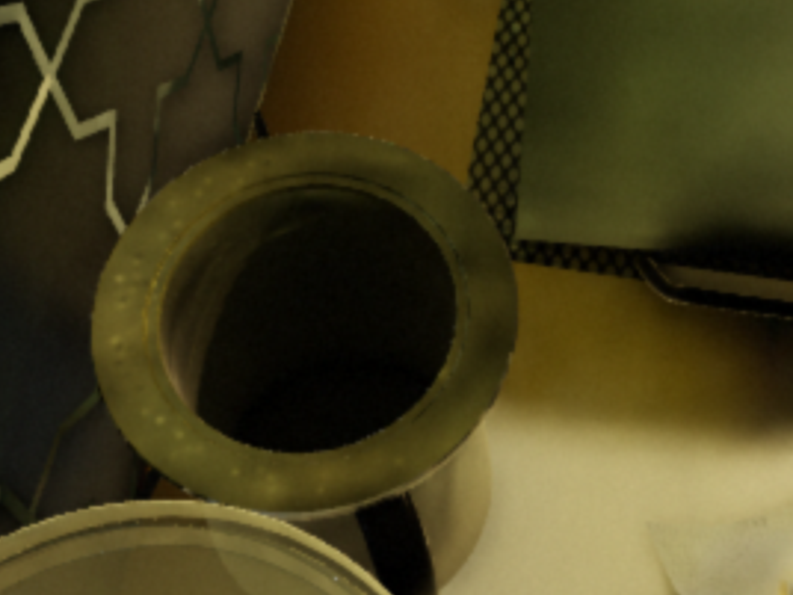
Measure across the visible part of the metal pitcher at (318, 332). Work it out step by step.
Real size ≈ 13.2 cm
Opposite edges: (130, 223), (484, 429)
Apparent size = √((484 - 130)² + (429 - 223)²) = 410 px
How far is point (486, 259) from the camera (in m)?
0.41
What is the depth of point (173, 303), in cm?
41.1
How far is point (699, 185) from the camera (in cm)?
53.3
